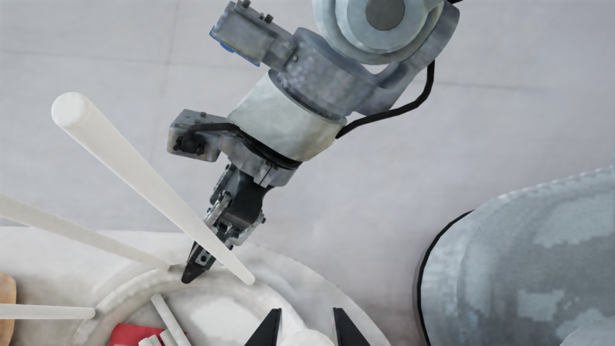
Question: Which is further off, the white rod at pixel <49, 312> or pixel <189, 272>?
Answer: pixel <189, 272>

Question: Work out how far pixel <335, 7> is from the camera's viewpoint. Round it.
Answer: 15 in

Question: Relative to the camera, is pixel <322, 31> farther off than pixel <452, 256>? (yes/no)
Answer: no

Question: Estimate the distance between the camera and pixel <440, 333>. Round it.
Answer: 28 in

Question: Determine the distance from pixel <335, 7> to the white rod at pixel <49, 312>. Round it.
Answer: 12 in

Question: Could you estimate how far pixel <380, 61> is from the camera? Round it.
Answer: 15 in

Question: Length of the straight line joining pixel <189, 272> and pixel <440, 333>? Round it.
Answer: 15 in

Question: So how far away from us is pixel <260, 204> in this picture? Round it.
Answer: 17 in

